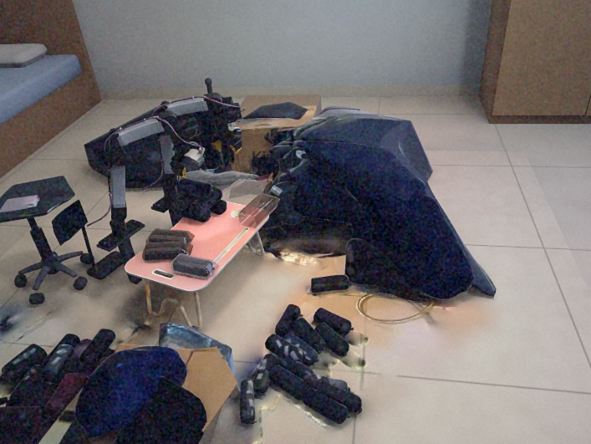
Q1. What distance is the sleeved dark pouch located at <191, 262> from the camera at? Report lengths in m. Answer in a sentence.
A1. The estimated depth of the sleeved dark pouch located at <191, 262> from the camera is 1.90 m.

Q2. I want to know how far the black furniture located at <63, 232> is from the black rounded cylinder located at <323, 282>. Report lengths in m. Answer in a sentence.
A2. The vector from the black furniture located at <63, 232> to the black rounded cylinder located at <323, 282> has a length of 1.12 m.

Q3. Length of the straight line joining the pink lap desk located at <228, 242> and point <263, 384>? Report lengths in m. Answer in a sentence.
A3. The Euclidean distance from the pink lap desk located at <228, 242> to point <263, 384> measures 0.63 m.

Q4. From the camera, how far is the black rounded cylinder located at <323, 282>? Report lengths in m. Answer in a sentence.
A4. Relative to the camera, the black rounded cylinder located at <323, 282> sits at a depth of 2.15 m.

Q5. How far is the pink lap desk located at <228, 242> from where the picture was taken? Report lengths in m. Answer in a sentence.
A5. The pink lap desk located at <228, 242> is at a depth of 2.09 m.

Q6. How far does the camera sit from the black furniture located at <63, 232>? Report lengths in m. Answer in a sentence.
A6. From the viewpoint of this photo, the black furniture located at <63, 232> is 2.08 m away.

